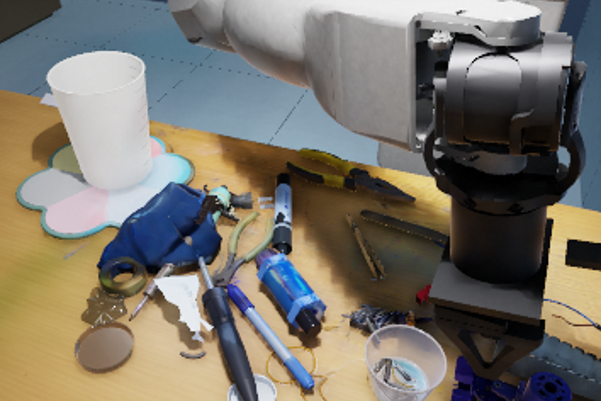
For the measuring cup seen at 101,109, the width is 91 millimetres.
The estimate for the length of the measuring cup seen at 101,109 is 160 millimetres.
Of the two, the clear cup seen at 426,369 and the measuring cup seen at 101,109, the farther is the measuring cup.
